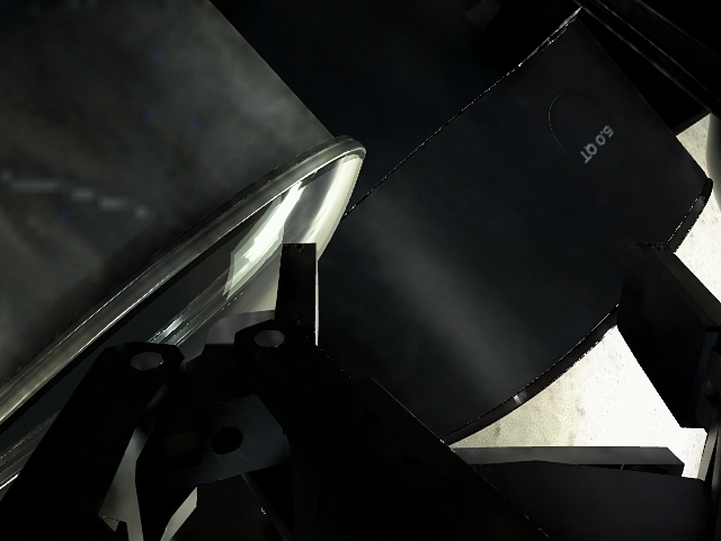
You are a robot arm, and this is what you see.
[request] am i right that pixel [100, 260] is further from camera than pixel [143, 502]
Return JSON.
[reply] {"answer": true}
[request] depth from camera for pixel [300, 402]
In cm, please. Return JSON.
[reply] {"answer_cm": 10.0}
[request] distance from pixel [100, 260] to pixel [115, 445]? In cm, please. Return JSON.
[reply] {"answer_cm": 8.5}
[request] Check which of pixel [416, 253] and pixel [115, 445] is farther from the camera. Return JSON.
[reply] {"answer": "pixel [416, 253]"}
[request] How long would a straight line from pixel [678, 452] to pixel [300, 402] be? In cm, please. Return JSON.
[reply] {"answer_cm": 75.4}
[request] From where the camera stands, is pixel [459, 186] or pixel [678, 452] closer? Return JSON.
[reply] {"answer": "pixel [459, 186]"}
